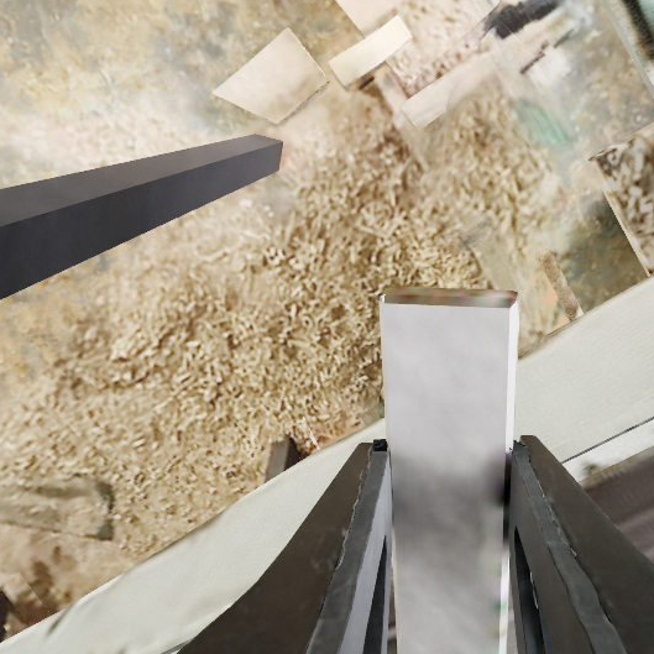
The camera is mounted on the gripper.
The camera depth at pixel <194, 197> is 72.5 centimeters.
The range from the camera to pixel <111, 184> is 57.1 centimeters.
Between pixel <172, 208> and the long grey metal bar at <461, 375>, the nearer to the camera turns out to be the long grey metal bar at <461, 375>.
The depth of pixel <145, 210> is 61.6 centimeters.
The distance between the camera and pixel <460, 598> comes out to 10.1 centimeters.
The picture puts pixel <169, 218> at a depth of 67.7 centimeters.
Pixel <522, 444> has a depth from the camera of 8.4 centimeters.
